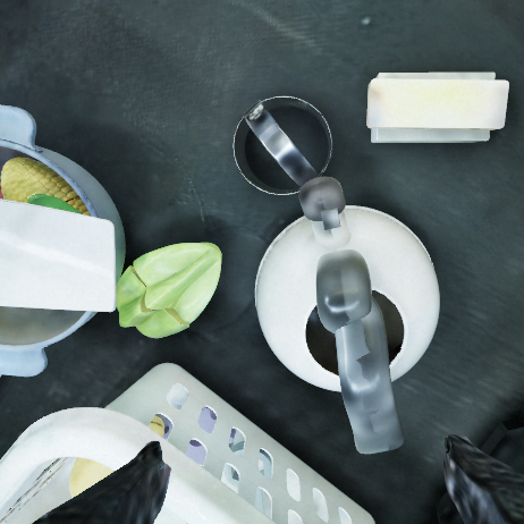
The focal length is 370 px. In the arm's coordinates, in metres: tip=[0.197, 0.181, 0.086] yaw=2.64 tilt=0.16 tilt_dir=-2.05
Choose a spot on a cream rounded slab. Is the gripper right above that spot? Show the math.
Cream rounded slab: pixel (432, 94)
Where the gripper would land: (309, 284)
Offset right in the image ≈ 0.068 m
Offset up in the image ≈ 0.101 m
Image right, in the arm's axes = (cos(yaw), sin(yaw)) = (cos(2.64), sin(2.64)) = (-0.877, 0.481)
Image up, in the arm's axes = (-sin(yaw), cos(yaw)) = (-0.481, -0.877)
Move = offset right * image right + offset up * image up = 0.068 * (-0.877, 0.481) + 0.101 * (-0.481, -0.877) = (-0.108, -0.056) m
Goal = tip + move = (0.197, 0.181) + (-0.108, -0.056) = (0.089, 0.125) m
Distance to move = sqrt((-0.108)^2 + (-0.056)^2) = 0.122 m
Lined up (within 0.02 m)? 0.122 >= 0.02, so no
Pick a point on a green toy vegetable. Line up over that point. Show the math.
Green toy vegetable: pixel (135, 298)
Where the gripper would land: (309, 284)
Offset right in the image ≈ -0.110 m
Offset up in the image ≈ -0.020 m
Image right, in the arm's axes = (cos(yaw), sin(yaw)) = (cos(2.64), sin(2.64)) = (-0.877, 0.481)
Image up, in the arm's axes = (-sin(yaw), cos(yaw)) = (-0.481, -0.877)
Move = offset right * image right + offset up * image up = -0.110 * (-0.877, 0.481) + (-0.020) * (-0.481, -0.877) = (0.106, -0.035) m
Goal = tip + move = (0.197, 0.181) + (0.106, -0.035) = (0.303, 0.146) m
Distance to move = sqrt(0.106^2 + (-0.035)^2) = 0.112 m
Already lined up (within 0.02 m)? 0.112 >= 0.02, so no
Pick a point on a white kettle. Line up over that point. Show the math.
White kettle: pixel (360, 275)
Where the gripper would land: (309, 284)
Offset right in the image ≈ 0.020 m
Offset up in the image ≈ 0.021 m
Image right, in the arm's axes = (cos(yaw), sin(yaw)) = (cos(2.64), sin(2.64)) = (-0.877, 0.481)
Image up, in the arm's axes = (-sin(yaw), cos(yaw)) = (-0.481, -0.877)
Move = offset right * image right + offset up * image up = 0.020 * (-0.877, 0.481) + 0.021 * (-0.481, -0.877) = (-0.028, -0.009) m
Goal = tip + move = (0.197, 0.181) + (-0.028, -0.009) = (0.169, 0.172) m
Distance to move = sqrt((-0.028)^2 + (-0.009)^2) = 0.029 m
Already lined up (within 0.02 m)? 0.029 >= 0.02, so no
